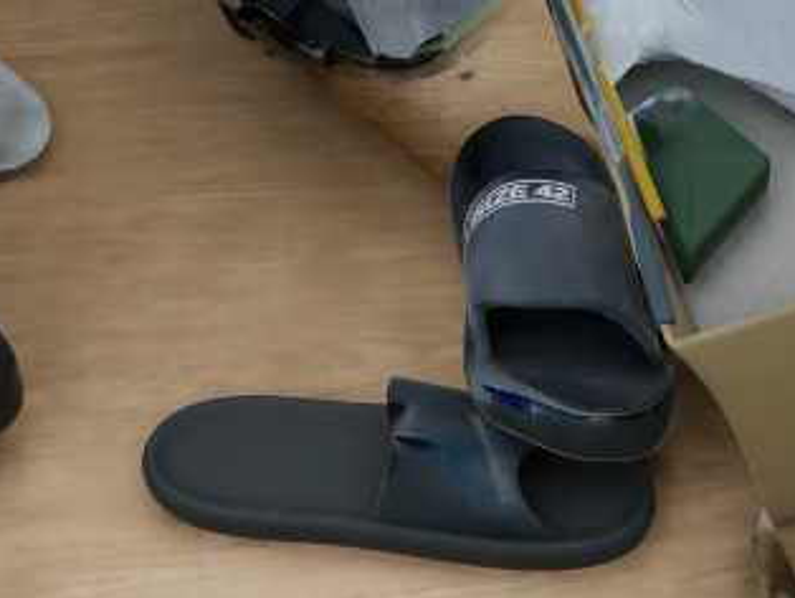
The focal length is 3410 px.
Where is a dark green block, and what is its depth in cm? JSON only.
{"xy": [722, 193], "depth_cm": 168.3}
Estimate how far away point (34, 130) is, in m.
1.958
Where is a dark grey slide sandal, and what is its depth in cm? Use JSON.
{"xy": [581, 356], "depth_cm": 174.4}
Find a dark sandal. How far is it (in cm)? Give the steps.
Position in the image: (274, 467)
Edge pixels: (149, 436), (655, 498)
Size in pixels = √((655 − 149)² + (498 − 436)²) = 510 px
Actual size ≈ 27.0 cm
Distance = focal length × actual size / size in pixels = 3410 × 27.0 / 510 = 180.5 cm
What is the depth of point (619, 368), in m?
1.738
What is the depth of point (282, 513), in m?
1.778
